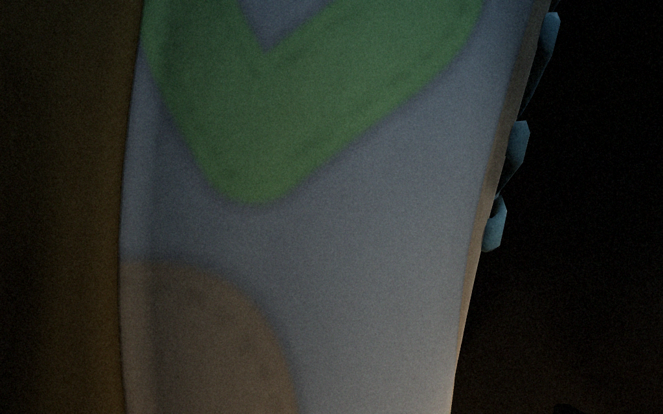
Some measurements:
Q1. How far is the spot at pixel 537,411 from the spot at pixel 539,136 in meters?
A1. 0.102 metres

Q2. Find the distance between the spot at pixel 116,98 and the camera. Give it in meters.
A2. 0.034 metres

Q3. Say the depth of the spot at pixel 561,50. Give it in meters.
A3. 0.153 metres

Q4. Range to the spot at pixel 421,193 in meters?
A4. 0.040 metres

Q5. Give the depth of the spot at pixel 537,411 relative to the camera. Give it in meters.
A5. 0.162 metres

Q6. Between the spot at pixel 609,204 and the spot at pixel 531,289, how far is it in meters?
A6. 0.041 metres

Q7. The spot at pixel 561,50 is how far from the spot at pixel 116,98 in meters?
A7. 0.162 metres

